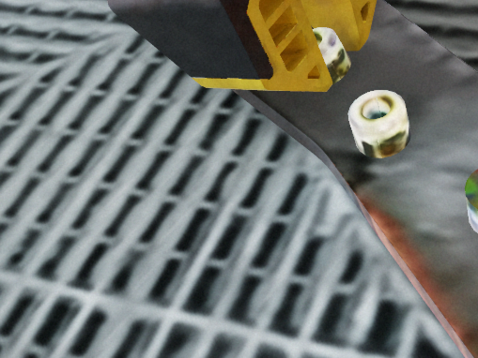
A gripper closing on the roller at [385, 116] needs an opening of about 18 millimeters.
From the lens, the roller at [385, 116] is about 275 millimeters away.
